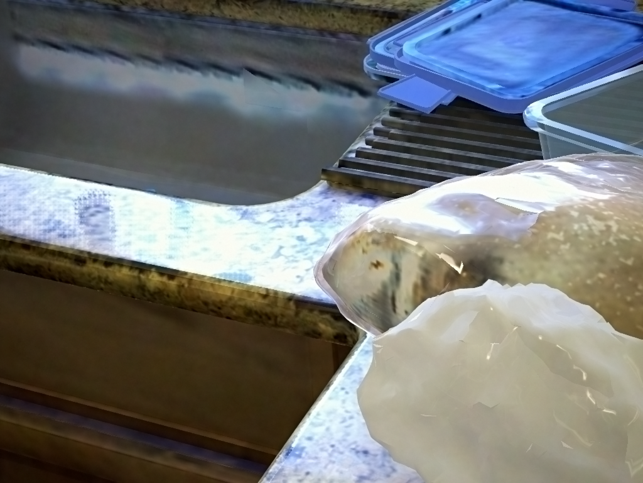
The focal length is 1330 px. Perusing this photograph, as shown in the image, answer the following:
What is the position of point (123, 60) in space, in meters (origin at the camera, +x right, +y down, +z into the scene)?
(-0.216, -0.198, 1.455)

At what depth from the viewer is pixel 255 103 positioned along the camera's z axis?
140.8cm

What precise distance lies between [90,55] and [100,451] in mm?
517

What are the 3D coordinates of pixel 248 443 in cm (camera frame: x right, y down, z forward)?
(-5.8, 15.9, 105.2)

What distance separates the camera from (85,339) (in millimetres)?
1066

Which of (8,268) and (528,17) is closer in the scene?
(8,268)

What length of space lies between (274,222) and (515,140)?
204 mm

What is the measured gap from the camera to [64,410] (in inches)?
45.47

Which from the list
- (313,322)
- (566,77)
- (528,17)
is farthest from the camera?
(528,17)

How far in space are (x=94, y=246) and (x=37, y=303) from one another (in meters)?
0.121

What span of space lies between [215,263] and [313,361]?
0.341 feet

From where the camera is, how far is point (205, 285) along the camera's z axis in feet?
3.046

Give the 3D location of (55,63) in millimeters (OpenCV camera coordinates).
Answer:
(-299, -200, 1499)

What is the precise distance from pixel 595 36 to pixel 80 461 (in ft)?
1.868

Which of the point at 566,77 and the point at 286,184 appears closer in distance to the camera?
the point at 566,77

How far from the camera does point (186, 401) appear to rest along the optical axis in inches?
41.50

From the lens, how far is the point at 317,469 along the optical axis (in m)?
0.759

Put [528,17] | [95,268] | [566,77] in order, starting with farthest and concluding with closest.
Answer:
[528,17] > [566,77] > [95,268]

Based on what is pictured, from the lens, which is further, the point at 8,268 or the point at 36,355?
the point at 36,355

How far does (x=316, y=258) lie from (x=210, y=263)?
0.076 m

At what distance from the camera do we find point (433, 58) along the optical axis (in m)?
1.091

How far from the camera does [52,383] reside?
111.4cm

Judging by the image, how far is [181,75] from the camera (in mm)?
1432
